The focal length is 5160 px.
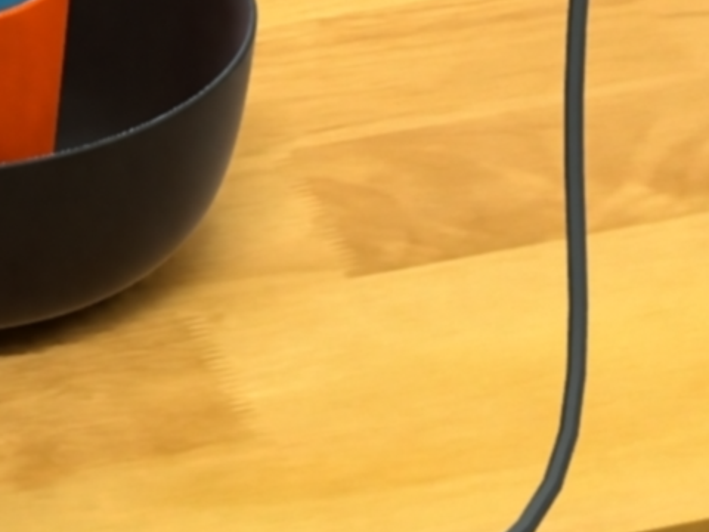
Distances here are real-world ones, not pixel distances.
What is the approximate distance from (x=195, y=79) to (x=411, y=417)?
0.154 metres

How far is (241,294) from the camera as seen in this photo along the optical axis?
4.608 ft

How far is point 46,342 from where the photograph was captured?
138.5 centimetres

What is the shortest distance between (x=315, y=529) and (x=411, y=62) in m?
0.255

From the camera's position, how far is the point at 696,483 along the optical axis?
4.310 feet

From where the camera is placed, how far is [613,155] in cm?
146.7

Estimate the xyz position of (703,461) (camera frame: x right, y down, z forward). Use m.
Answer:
(0.090, 0.050, 1.323)

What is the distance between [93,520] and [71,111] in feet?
0.677

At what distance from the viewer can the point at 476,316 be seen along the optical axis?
4.561ft

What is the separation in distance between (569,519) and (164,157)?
152 millimetres

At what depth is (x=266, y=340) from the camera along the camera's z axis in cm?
138.3

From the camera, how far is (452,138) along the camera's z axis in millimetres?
1479

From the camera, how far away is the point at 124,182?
135.4cm

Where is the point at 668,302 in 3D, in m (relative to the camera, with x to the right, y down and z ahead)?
(0.085, 0.010, 1.394)

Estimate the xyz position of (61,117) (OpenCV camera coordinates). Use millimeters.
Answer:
(-84, -43, 1482)

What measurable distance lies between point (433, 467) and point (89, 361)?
10.8cm

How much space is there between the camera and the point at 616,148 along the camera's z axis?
4.825 ft
